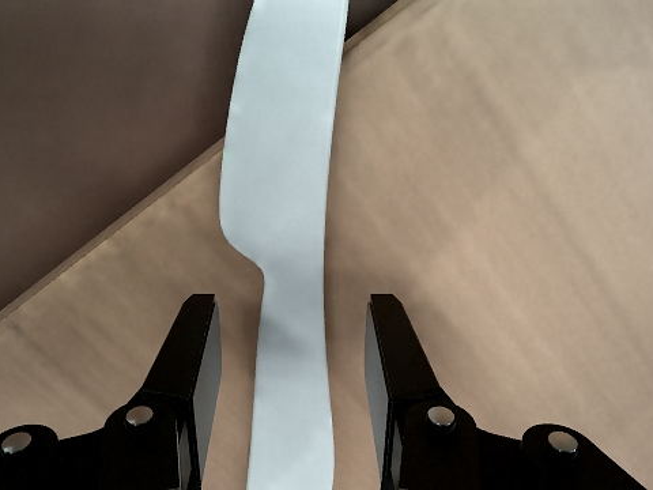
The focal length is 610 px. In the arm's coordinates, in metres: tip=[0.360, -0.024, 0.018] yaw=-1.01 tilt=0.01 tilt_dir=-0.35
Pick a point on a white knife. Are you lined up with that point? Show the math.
White knife: at (285, 48)
Spot straight below the gripper: (293, 314)
Offset right in the picture ≈ -0.001 m
Offset up in the picture ≈ 0.066 m
Picture right, in the arm's axes = (cos(yaw), sin(yaw)) = (cos(-1.01), sin(-1.01)) = (0.532, -0.847)
Picture up, in the arm's axes = (-sin(yaw), cos(yaw)) = (0.847, 0.532)
Move = offset right · picture right + offset up · picture up = -0.001 · (0.532, -0.847) + 0.066 · (0.847, 0.532) = (0.055, 0.036) m
New position = tip + move = (0.360, -0.024) + (0.055, 0.036) = (0.415, 0.012) m
Distance to move = √(0.055² + 0.036²) = 0.066 m
Lined up (within 0.02 m)? 0.066 ≥ 0.02, so no
